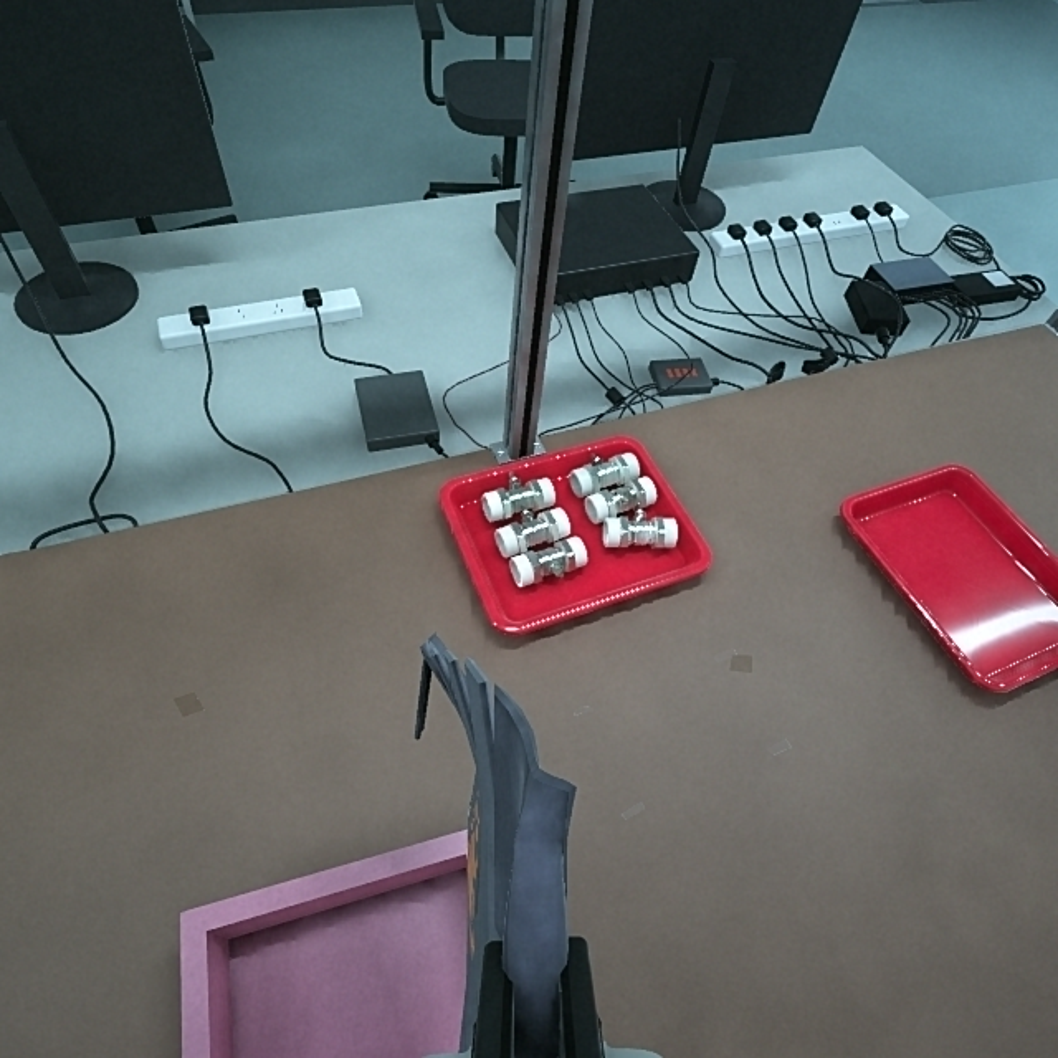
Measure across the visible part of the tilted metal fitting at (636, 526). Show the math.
Real size ≈ 8.5 cm
Edges: (603, 526), (664, 526)
Size in pixels = 664 - 603 = 61 px
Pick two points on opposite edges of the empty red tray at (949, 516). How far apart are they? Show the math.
Real size ≈ 32.9 cm
Edges: (900, 479), (1053, 669)
Size in pixels = sqrt((1053 - 900)^2 + (669 - 479)^2) = 244 px
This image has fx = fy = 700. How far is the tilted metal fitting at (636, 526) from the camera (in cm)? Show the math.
Distance = focal length * real size / size in pixels = 700 * 8.5 / 61 = 97.5 cm
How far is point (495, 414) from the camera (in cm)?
116.9
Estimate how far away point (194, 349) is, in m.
1.20
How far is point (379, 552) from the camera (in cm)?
97.9
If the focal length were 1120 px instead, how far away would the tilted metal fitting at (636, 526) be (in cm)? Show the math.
Distance = focal length * real size / size in pixels = 1120 * 8.5 / 61 = 156.1 cm
